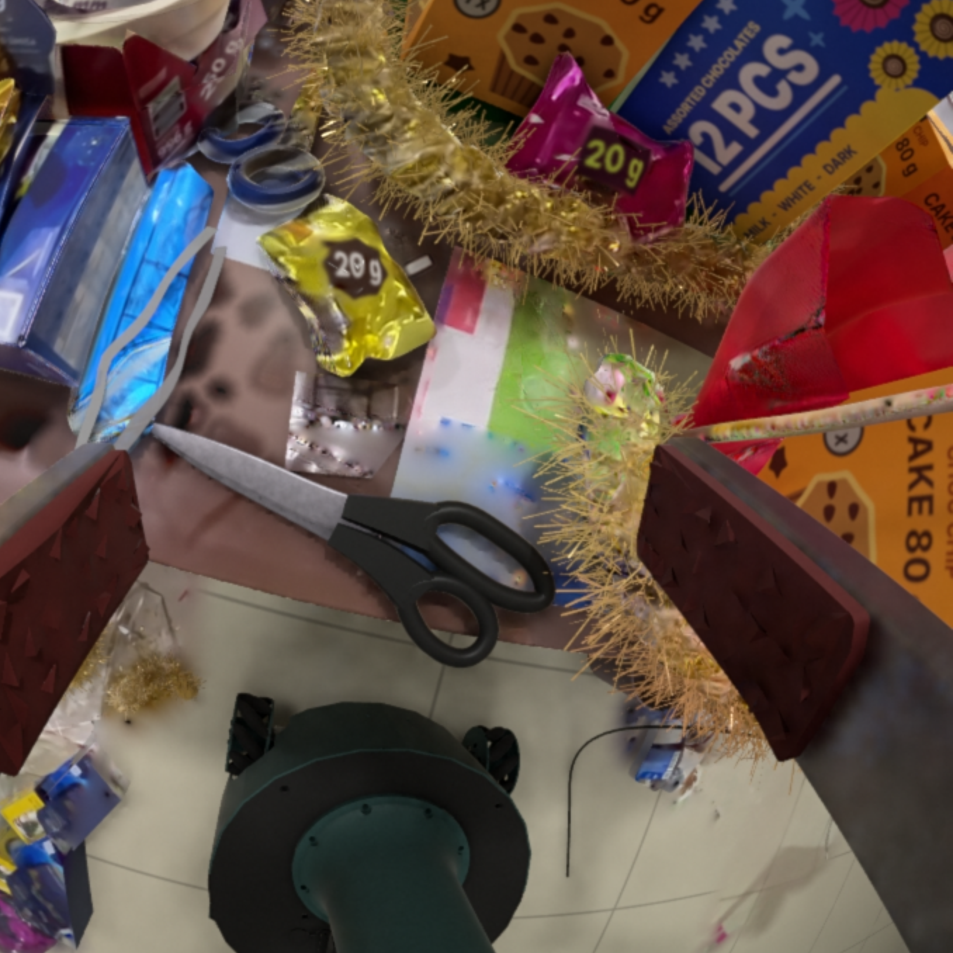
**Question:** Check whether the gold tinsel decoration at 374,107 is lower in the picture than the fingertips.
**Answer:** No.

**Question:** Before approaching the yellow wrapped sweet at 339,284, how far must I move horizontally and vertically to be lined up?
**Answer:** Move the gripper 2.0 centimeters to the left and 1.8 centimeters up.

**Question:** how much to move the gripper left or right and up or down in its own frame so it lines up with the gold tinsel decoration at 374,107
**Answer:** In the gripper's own frame, pointing the fingers straight at the gold tinsel decoration at 374,107 calls for a shift of 0.5 centimeters to the left and 8.7 centimeters up.

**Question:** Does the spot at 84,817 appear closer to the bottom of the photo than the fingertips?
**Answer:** Yes.

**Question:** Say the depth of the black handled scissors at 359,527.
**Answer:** About 22.0 centimeters from the camera.

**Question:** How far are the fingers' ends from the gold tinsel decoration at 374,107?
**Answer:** About 17.1 centimeters.

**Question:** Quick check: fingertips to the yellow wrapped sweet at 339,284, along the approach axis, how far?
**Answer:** Approximately 16.0 centimeters.

